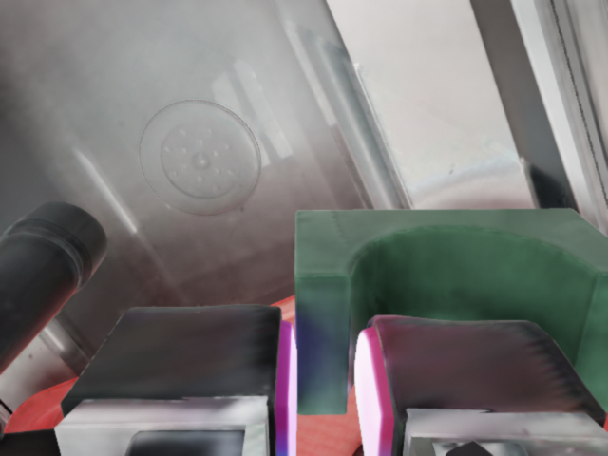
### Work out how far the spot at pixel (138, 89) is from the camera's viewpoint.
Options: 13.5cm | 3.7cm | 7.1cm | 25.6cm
25.6cm

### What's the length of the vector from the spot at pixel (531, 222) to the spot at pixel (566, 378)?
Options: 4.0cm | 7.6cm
4.0cm

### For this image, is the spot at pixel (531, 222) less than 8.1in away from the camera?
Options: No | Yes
Yes

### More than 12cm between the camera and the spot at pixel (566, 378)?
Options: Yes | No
No

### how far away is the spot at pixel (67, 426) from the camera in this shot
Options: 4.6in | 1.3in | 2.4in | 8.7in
2.4in

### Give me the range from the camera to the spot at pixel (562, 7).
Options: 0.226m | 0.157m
0.157m

